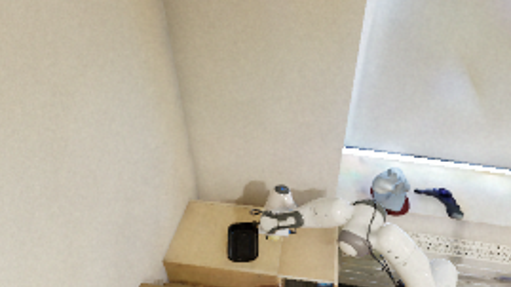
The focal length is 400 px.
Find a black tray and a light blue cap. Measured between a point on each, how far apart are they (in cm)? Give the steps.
Black tray: pixel (244, 248), depth ≈ 196.3 cm
Light blue cap: pixel (394, 198), depth ≈ 206.3 cm
Offset in the image plane ≈ 80.4 cm
Depth offset = 206.3 - 196.3 = 10.0 cm
Total distance = sqrt(offset in the image plane^2 + depth offset^2) = sqrt(80.4^2 + 10.0^2) = 81.0 cm
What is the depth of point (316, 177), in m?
2.064
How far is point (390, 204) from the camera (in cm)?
205.3
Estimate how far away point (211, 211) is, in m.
2.133
